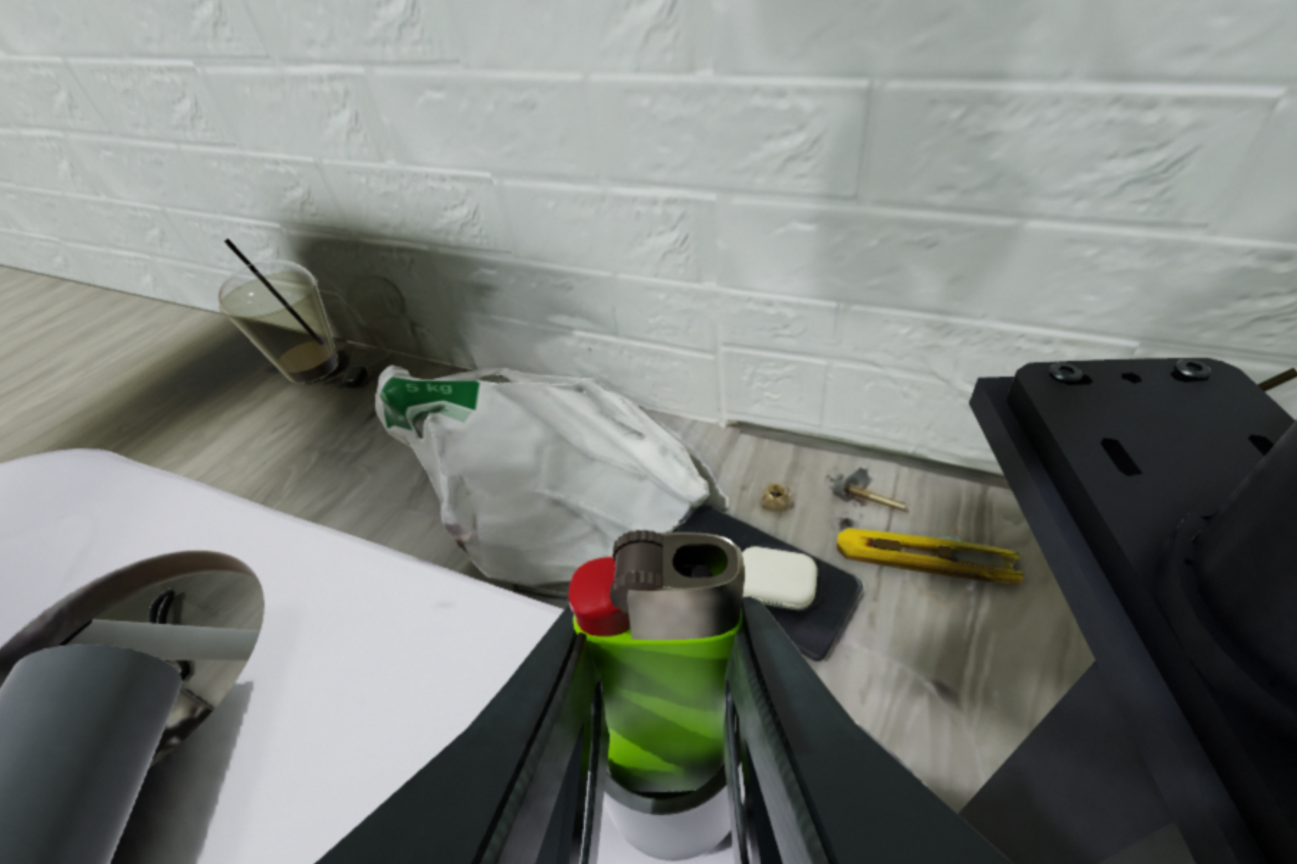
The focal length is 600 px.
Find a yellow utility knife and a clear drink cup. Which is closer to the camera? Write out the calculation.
Yellow utility knife: at (928, 561), depth ≈ 46.1 cm
Clear drink cup: at (269, 316), depth ≈ 62.6 cm
Comparison: 46.1 < 62.6
Closer: yellow utility knife
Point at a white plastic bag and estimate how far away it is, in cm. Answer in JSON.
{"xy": [521, 515], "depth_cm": 46.1}
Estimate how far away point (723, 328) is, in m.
0.522
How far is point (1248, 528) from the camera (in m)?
0.117
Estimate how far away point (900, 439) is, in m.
0.537
